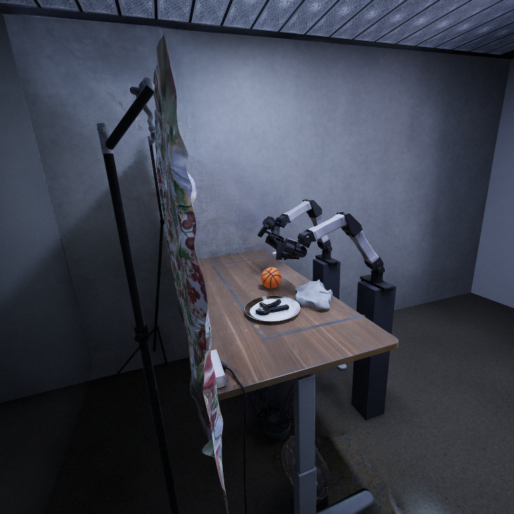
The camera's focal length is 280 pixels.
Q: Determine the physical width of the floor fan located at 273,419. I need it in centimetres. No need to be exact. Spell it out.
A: twenty-one centimetres
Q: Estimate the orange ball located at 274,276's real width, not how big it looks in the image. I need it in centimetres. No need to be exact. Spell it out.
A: eleven centimetres
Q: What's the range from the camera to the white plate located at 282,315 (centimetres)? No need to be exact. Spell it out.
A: one hundred twenty-six centimetres
